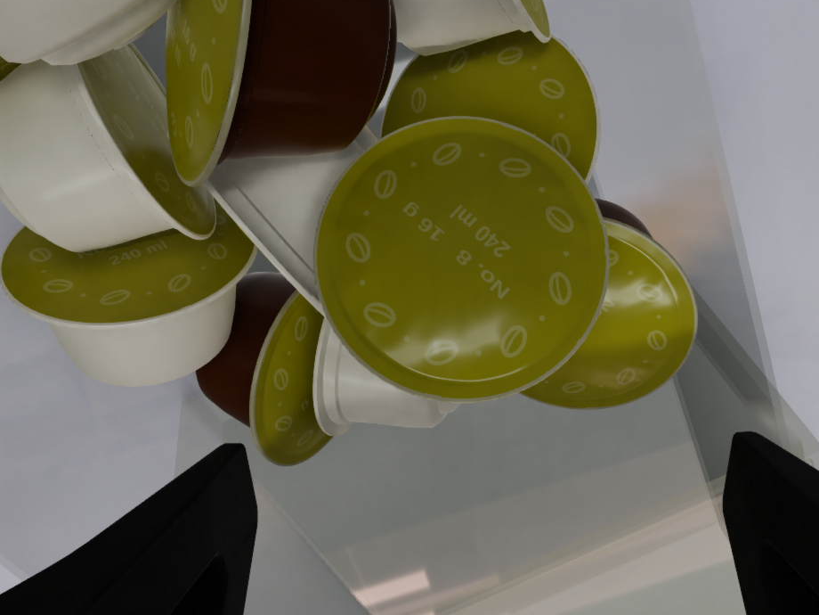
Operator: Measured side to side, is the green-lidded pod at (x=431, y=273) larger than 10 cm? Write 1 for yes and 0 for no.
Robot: 0
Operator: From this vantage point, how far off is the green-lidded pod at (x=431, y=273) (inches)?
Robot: 5.9 in
